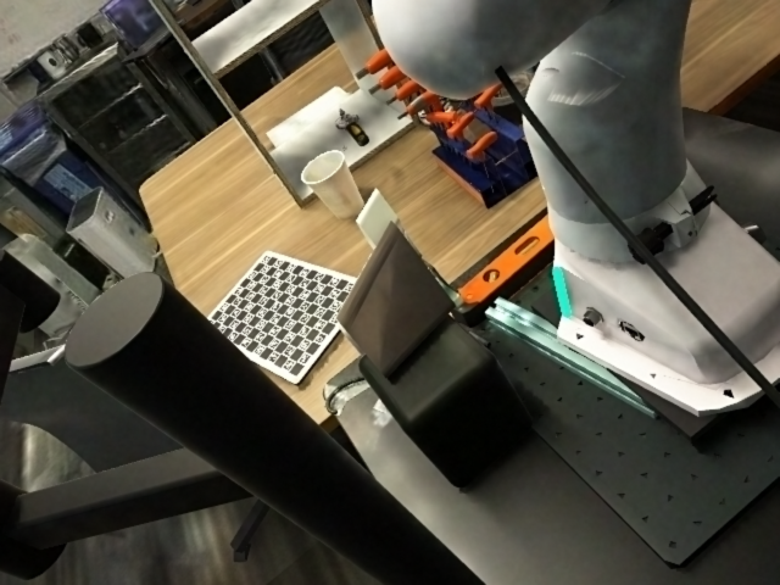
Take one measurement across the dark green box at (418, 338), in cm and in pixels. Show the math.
True size ≈ 9.7 cm
Edge pixels: (365, 378), (450, 315)
Size in pixels = √((450 - 365)² + (378 - 315)²) = 106 px
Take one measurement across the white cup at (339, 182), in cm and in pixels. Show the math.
True size ≈ 7.4 cm
Edge pixels: (321, 199), (350, 172)
Size in pixels = √((350 - 321)² + (199 - 172)²) = 40 px
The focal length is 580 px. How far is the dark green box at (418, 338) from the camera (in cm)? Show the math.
Distance from the camera = focal length × true size / size in pixels = 580 × 9.7 / 106 = 53.1 cm
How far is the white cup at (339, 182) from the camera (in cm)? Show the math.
Distance from the camera = focal length × true size / size in pixels = 580 × 7.4 / 40 = 107.3 cm
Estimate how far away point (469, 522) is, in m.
0.53
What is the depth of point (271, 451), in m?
0.18
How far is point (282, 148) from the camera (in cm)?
140.2
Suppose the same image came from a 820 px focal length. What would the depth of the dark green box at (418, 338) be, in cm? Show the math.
Distance from the camera = focal length × true size / size in pixels = 820 × 9.7 / 106 = 75.0 cm
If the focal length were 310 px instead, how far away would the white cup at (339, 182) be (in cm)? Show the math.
Distance from the camera = focal length × true size / size in pixels = 310 × 7.4 / 40 = 57.4 cm
